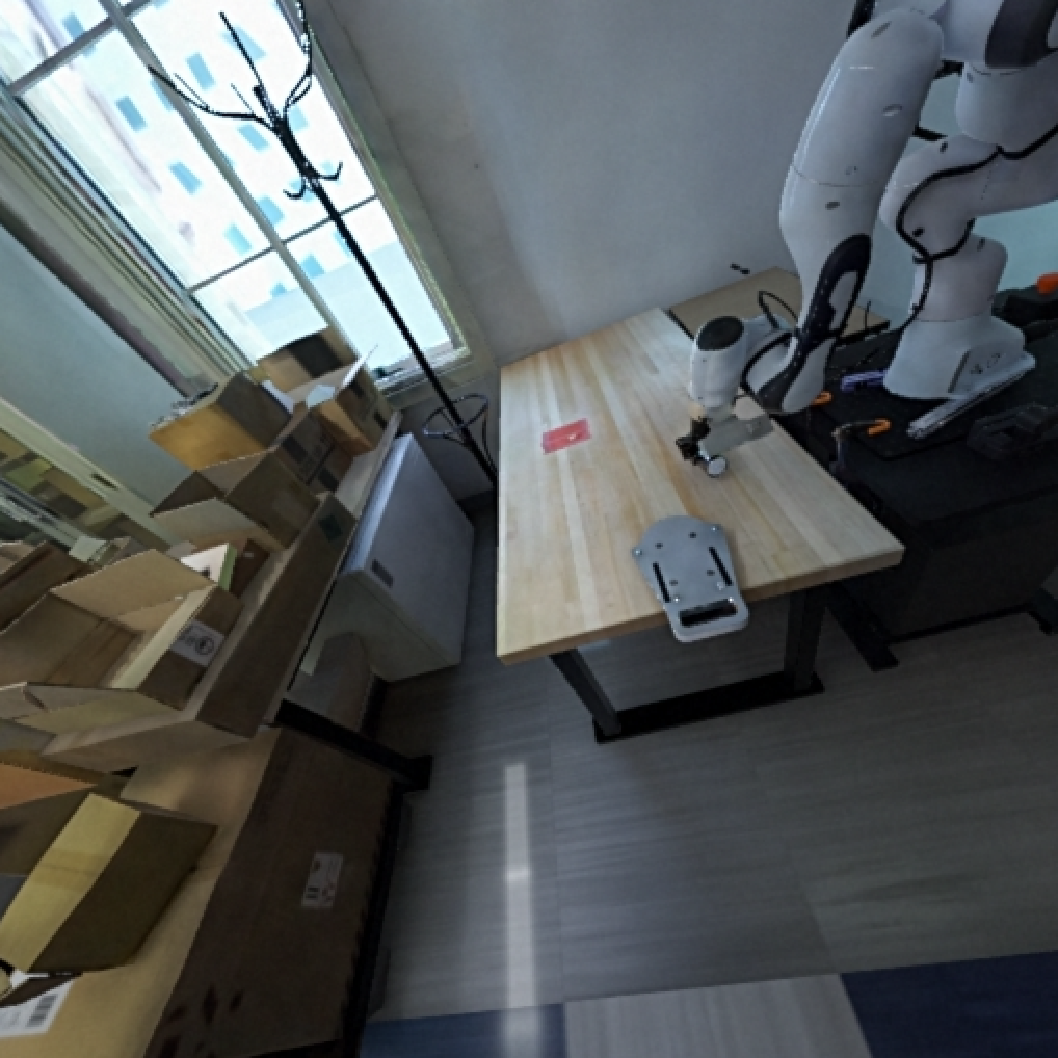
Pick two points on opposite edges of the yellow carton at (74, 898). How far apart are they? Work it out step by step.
Physical size ≈ 24.9 cm
Opposite edges: (33, 870), (145, 947)
Size in pixels = √((145 − 33)² + (947 − 870)²) = 136 px
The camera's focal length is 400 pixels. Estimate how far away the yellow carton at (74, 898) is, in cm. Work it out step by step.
Distance from the camera = focal length × physical size ÷ size in pixels = 400 × 24.9 ÷ 136 = 73.2 cm
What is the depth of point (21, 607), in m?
0.908
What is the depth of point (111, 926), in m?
0.710
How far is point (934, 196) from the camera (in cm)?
60.6
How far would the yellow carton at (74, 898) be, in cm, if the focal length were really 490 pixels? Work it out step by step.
Distance from the camera = focal length × physical size ÷ size in pixels = 490 × 24.9 ÷ 136 = 89.7 cm
